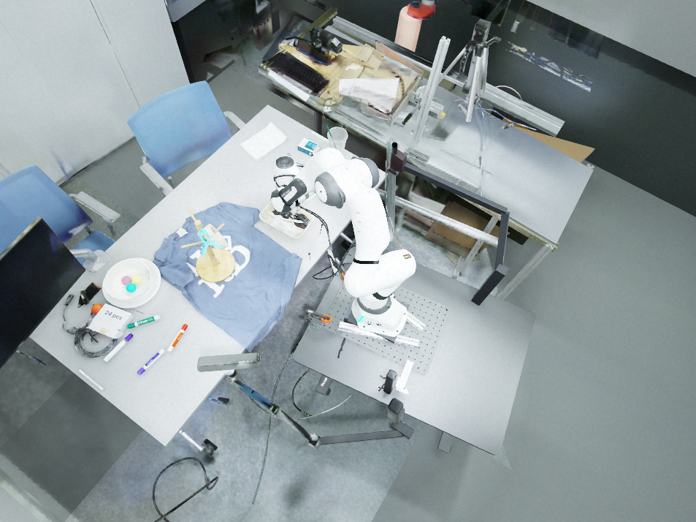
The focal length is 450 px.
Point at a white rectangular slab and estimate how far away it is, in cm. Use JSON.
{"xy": [256, 143], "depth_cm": 227.3}
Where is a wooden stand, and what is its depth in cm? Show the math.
Location: (214, 263)
Edges: (197, 260), (234, 270)
Size in the image = sqrt((234 - 197)^2 + (270 - 260)^2) = 38 px
Physical size: about 16.5 cm
Distance from the camera = focal length * physical size / size in the image = 450 * 16.5 / 38 = 195.4 cm
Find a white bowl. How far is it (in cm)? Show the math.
Location: (115, 286)
Edges: (104, 279), (151, 279)
Size in the image = 151 - 104 = 47 px
Physical size: about 18.6 cm
Distance from the camera = focal length * physical size / size in the image = 450 * 18.6 / 47 = 178.1 cm
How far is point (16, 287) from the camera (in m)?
1.425
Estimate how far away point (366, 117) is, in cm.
242.3
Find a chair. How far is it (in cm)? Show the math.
Location: (166, 134)
Edges: (142, 161), (214, 96)
Size in the image = sqrt((214 - 142)^2 + (161 - 96)^2) = 97 px
Physical size: about 49.1 cm
Distance from the camera = focal length * physical size / size in the image = 450 * 49.1 / 97 = 227.8 cm
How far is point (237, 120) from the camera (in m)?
2.416
